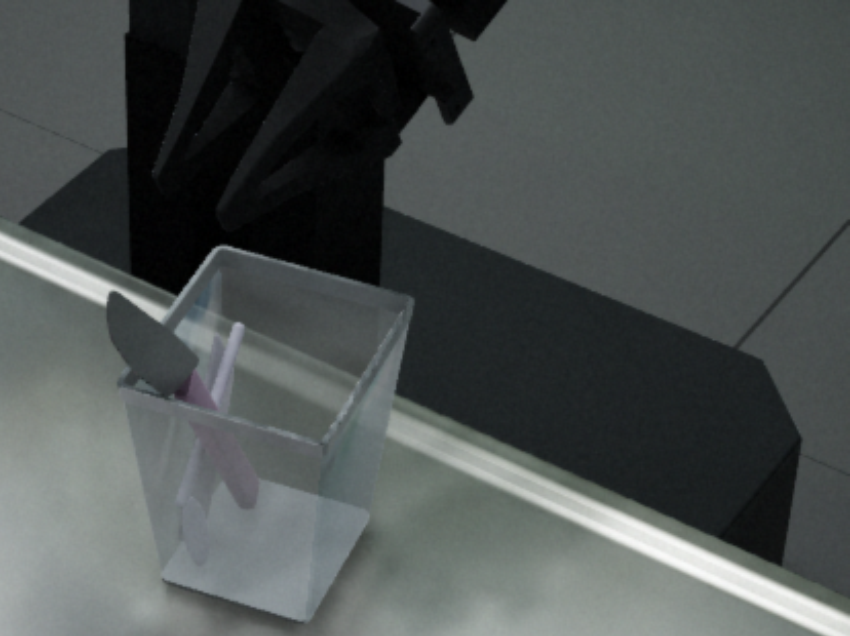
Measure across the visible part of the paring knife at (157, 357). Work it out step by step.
Real size ≈ 2.2 cm
Edge pixels: (138, 377), (178, 337)
Size in pixels = √((178 - 138)² + (377 - 337)²) = 57 px
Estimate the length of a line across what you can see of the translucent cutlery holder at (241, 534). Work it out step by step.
Real size ≈ 13.7 cm
Edge pixels: (203, 594), (293, 263)
Size in pixels = √((293 - 203)² + (594 - 263)²) = 343 px
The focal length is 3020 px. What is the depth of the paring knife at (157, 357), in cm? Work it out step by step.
Depth = focal length · real size / size in pixels = 3020 · 2.2 / 57 = 116.6 cm
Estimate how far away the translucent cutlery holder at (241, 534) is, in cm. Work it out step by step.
Depth = focal length · real size / size in pixels = 3020 · 13.7 / 343 = 120.6 cm
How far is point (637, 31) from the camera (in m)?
2.966
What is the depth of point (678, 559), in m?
1.233
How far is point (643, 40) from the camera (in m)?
2.955
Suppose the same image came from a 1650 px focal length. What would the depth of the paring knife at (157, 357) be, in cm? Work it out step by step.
Depth = focal length · real size / size in pixels = 1650 · 2.2 / 57 = 63.7 cm
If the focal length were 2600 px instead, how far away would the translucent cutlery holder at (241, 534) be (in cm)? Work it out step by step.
Depth = focal length · real size / size in pixels = 2600 · 13.7 / 343 = 103.8 cm
